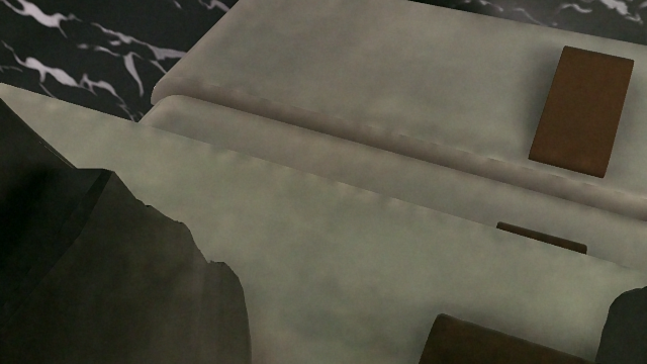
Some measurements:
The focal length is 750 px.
Q: I want to know how far the surface at (136,221) is from the surface at (625,137). Answer in mm.
A: 205
Q: Depth reading at the surface at (223,143)? Answer in mm.
A: 227
Q: depth from camera for the surface at (157,181)
Answer in mm.
A: 127
Q: Which would the camera see as farther away: the surface at (136,221) or the surface at (449,191)?
A: surface at (449,191)
Q: How far does the surface at (528,166) lie from the point of view of this shot? Answer in mm.
A: 208
Q: depth from camera for the surface at (625,137)
Answer in mm.
A: 215
Q: Using depth, how far is the surface at (528,166) from the surface at (157,181)? Answer in mm.
A: 117
Q: What depth does the camera see the surface at (36,328) at? Answer in mm.
A: 24
